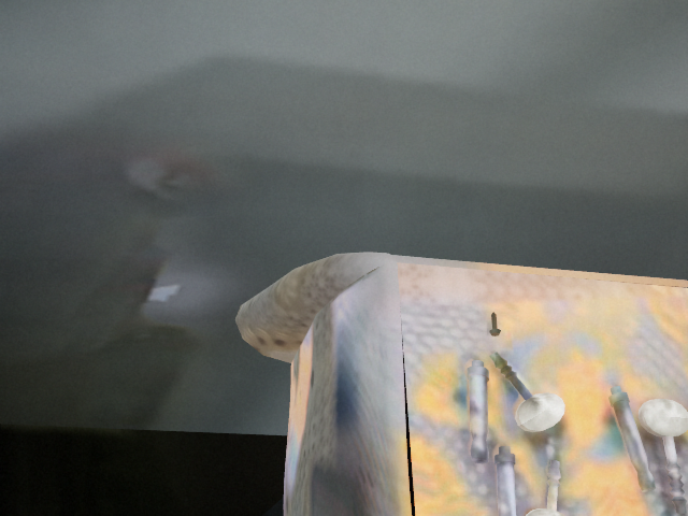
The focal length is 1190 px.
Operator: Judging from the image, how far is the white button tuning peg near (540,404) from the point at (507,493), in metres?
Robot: About 0.04 meters
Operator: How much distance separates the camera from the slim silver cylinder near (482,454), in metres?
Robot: About 0.43 meters
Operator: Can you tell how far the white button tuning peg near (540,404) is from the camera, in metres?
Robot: About 0.45 meters
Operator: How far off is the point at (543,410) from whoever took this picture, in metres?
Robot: About 0.44 meters
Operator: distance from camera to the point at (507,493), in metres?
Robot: About 0.43 meters
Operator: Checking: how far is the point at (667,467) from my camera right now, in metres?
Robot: About 0.46 meters
